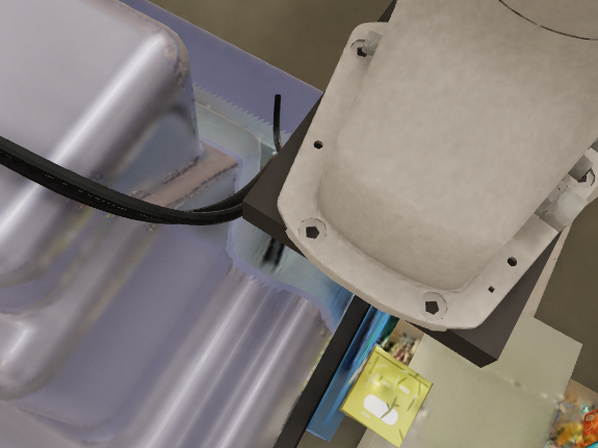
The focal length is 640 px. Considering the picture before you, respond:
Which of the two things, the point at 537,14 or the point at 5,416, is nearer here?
the point at 537,14

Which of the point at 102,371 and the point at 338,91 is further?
the point at 102,371

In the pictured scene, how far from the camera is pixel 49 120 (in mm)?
379

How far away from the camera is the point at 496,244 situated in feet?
1.048

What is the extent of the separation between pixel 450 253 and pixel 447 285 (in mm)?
34

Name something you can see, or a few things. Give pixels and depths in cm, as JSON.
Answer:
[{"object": "yellow snack pack", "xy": [374, 406], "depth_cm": 86.6}, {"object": "blue crate", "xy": [320, 424], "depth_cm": 86.6}]

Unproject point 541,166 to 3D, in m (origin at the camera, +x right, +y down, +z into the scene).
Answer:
(0.118, -0.028, 0.309)

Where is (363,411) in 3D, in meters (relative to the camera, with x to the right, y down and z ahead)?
(0.088, 0.254, 0.865)

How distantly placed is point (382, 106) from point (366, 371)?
2.058ft

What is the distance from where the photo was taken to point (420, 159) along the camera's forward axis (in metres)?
0.312

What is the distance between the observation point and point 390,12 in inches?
17.17

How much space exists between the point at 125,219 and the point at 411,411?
570 mm

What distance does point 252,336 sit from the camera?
2.363 feet

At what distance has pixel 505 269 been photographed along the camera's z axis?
37.0cm

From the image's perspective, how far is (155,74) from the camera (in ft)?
1.335

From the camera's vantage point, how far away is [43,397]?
1.439 ft

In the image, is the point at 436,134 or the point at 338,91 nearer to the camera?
the point at 436,134

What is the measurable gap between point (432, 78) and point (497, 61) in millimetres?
31
